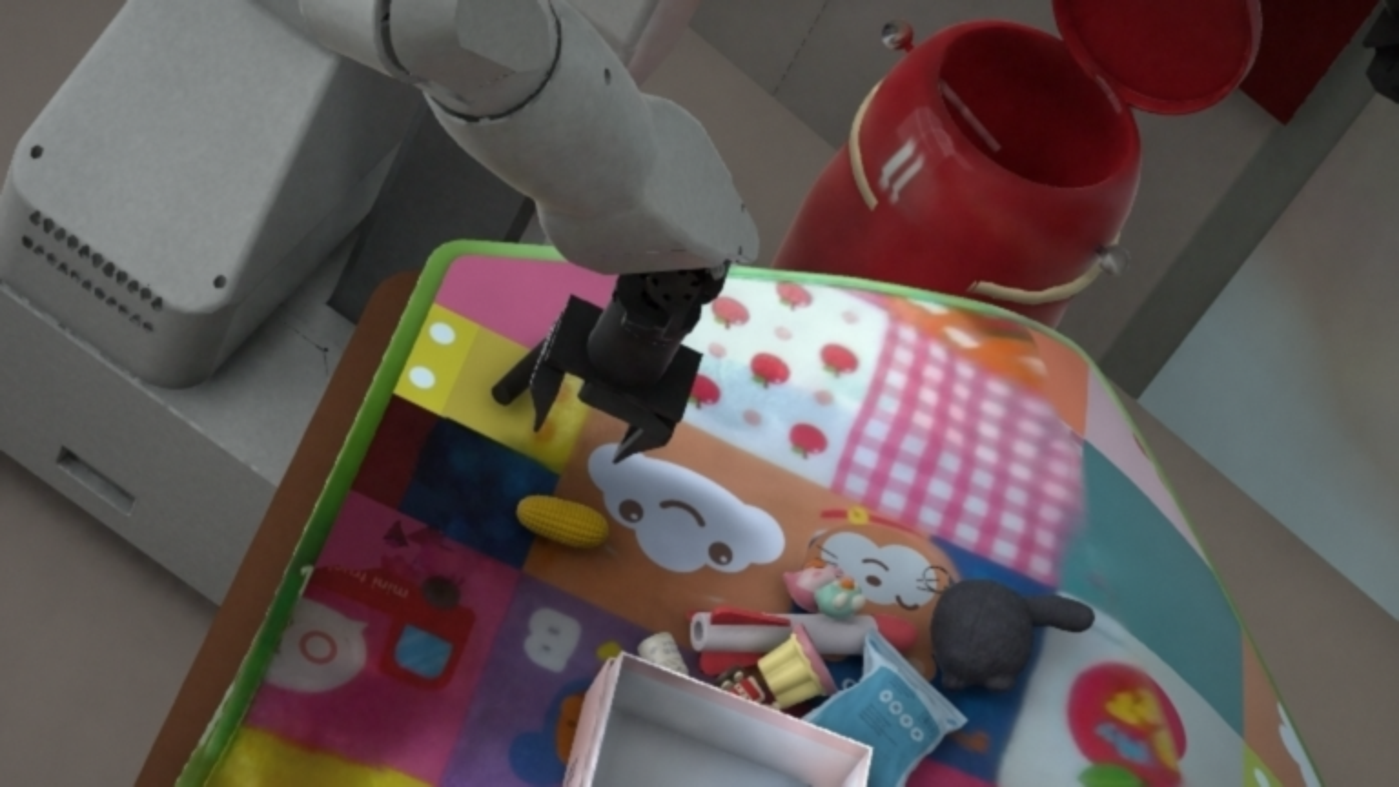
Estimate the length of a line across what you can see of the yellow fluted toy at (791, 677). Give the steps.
Physical span ≈ 4.3 cm
Endpoints: (775, 648), (804, 701)
Apparent span = √((804 − 775)² + (701 − 648)²) = 60 px
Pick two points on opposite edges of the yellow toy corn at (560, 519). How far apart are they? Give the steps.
Physical span ≈ 6.7 cm
Endpoints: (519, 506), (607, 535)
Apparent span = √((607 − 519)² + (535 − 506)²) = 93 px
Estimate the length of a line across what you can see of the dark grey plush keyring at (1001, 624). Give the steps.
Physical span ≈ 7.4 cm
Endpoints: (986, 686), (1010, 588)
Apparent span = √((1010 − 986)² + (686 − 588)²) = 101 px
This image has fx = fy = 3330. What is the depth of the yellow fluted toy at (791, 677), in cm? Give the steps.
Distance = focal length × physical span / apparent span = 3330 × 4.3 / 60 = 238.7 cm
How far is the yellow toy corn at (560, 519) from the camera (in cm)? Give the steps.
Distance = focal length × physical span / apparent span = 3330 × 6.7 / 93 = 239.9 cm
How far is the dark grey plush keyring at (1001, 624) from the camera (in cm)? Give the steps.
Distance = focal length × physical span / apparent span = 3330 × 7.4 / 101 = 244.0 cm
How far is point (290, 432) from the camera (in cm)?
273.1
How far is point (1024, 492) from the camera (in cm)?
259.6
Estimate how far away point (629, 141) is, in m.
2.00
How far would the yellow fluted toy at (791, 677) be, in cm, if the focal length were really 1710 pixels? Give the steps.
Distance = focal length × physical span / apparent span = 1710 × 4.3 / 60 = 122.5 cm
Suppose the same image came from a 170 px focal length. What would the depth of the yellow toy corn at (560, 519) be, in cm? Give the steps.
Distance = focal length × physical span / apparent span = 170 × 6.7 / 93 = 12.2 cm
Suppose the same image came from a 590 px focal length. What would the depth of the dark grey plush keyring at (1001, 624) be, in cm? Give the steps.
Distance = focal length × physical span / apparent span = 590 × 7.4 / 101 = 43.2 cm
